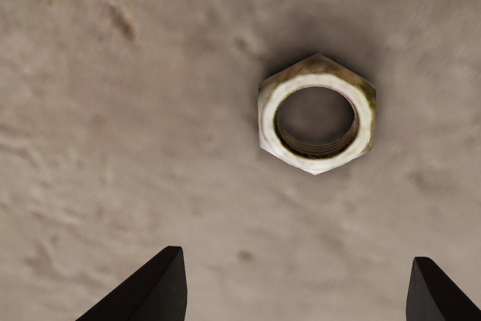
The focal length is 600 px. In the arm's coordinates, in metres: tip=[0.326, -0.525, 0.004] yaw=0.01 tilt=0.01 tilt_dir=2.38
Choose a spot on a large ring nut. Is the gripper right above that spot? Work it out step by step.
Large ring nut: pixel (290, 150)
Going straight down, the gripper lands at: (309, 90)
Gap right in the picture ≈ -0.005 m
Gap up in the picture ≈ -0.017 m
Picture right, in the arm's axes = (cos(yaw), sin(yaw)) = (cos(0.01), sin(0.01)) = (1.000, 0.010)
Picture up, in the arm's axes = (-sin(yaw), cos(yaw)) = (-0.010, 1.000)
Move = gap right * picture right + gap up * picture up = -0.005 * (1.000, 0.010) + (-0.017) * (-0.010, 1.000) = (-0.005, -0.017) m
New position = tip + move = (0.326, -0.525) + (-0.005, -0.017) = (0.321, -0.542) m
Length of the move = sqrt((-0.005)^2 + (-0.017)^2) = 0.018 m
Lined up (within 0.02 m)? 0.018 < 0.02, so yes
